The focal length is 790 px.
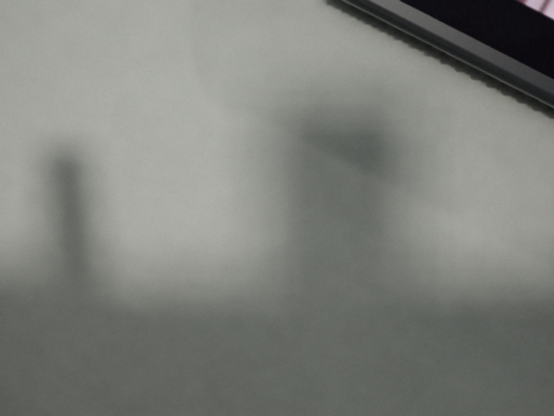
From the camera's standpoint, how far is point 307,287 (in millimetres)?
154

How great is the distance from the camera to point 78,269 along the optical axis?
157mm

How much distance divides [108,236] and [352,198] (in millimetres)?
48

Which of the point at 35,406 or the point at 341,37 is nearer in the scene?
the point at 341,37

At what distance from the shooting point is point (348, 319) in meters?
0.15

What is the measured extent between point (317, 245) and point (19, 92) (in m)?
0.06

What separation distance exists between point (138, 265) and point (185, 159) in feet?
0.08

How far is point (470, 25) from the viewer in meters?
0.13

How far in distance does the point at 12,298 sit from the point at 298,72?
0.240 feet

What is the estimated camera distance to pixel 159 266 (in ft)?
0.51

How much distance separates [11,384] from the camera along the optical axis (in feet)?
0.54

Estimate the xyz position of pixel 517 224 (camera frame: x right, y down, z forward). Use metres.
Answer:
(0.045, 0.003, 0.147)

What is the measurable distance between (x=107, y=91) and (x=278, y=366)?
0.06 metres

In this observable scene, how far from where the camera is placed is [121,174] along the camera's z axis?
15.1 centimetres

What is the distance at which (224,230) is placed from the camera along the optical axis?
0.15m

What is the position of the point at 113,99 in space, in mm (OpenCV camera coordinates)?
(-31, -20, 148)

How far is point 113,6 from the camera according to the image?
14.4 cm

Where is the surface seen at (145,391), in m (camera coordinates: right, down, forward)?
(-0.027, 0.038, 0.162)

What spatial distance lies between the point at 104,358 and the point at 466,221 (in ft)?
0.25

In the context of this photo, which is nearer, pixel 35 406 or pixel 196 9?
pixel 196 9
